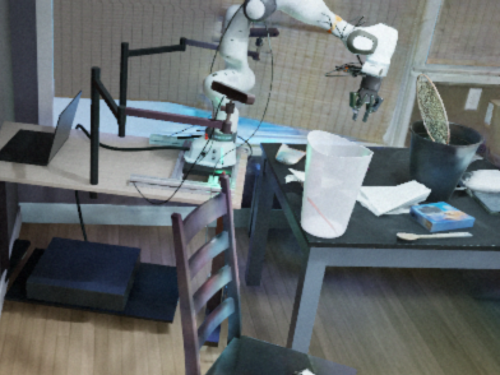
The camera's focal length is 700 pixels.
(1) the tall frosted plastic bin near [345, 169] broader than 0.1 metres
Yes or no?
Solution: yes
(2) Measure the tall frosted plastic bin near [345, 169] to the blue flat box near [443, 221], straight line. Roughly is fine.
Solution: 0.5 metres
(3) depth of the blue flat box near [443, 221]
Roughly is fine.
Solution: 2.6 metres
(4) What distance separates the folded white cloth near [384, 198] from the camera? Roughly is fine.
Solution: 2.8 metres
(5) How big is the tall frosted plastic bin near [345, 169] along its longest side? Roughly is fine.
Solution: 0.4 metres
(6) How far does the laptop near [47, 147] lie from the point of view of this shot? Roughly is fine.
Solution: 3.1 metres
